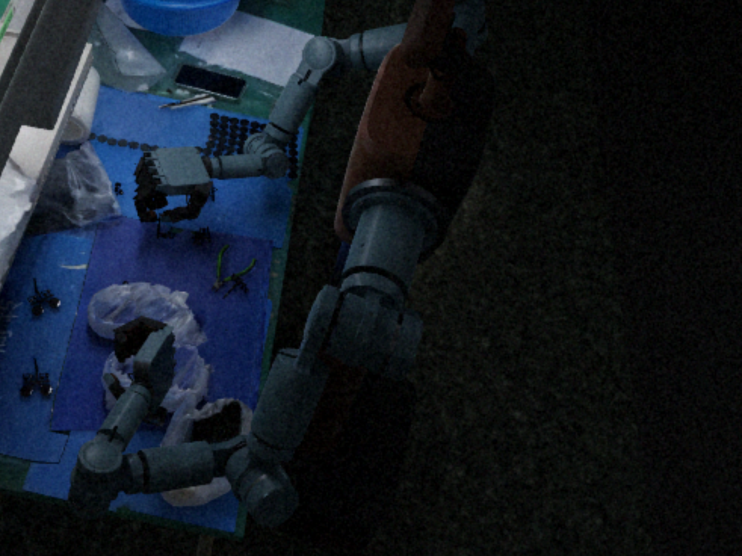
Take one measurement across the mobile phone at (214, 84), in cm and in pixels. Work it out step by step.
Physical span ~ 16.6 cm
Edges: (177, 75), (243, 91)
Span in the image = sqrt((243 - 177)**2 + (91 - 75)**2) = 68 px
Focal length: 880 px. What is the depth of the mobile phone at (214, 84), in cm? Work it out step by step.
Depth = focal length * physical span / span in the image = 880 * 16.6 / 68 = 214.8 cm
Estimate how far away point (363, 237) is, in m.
1.303
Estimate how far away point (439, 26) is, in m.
1.262
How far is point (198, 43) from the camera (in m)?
2.223
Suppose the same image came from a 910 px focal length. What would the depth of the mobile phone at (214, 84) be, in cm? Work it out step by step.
Depth = focal length * physical span / span in the image = 910 * 16.6 / 68 = 222.1 cm
